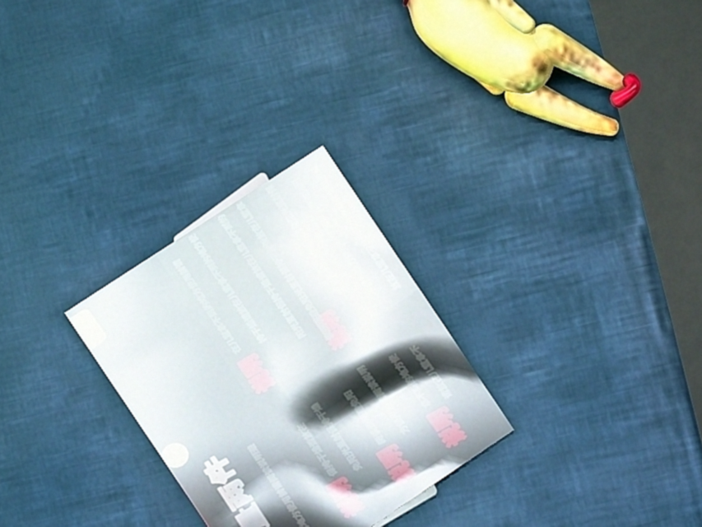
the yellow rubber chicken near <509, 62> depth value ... 126 centimeters.
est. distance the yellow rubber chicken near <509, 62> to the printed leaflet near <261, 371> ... 15 centimeters.
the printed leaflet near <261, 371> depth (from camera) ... 126 centimeters.
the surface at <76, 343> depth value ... 126 centimeters.
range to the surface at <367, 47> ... 128 centimeters.
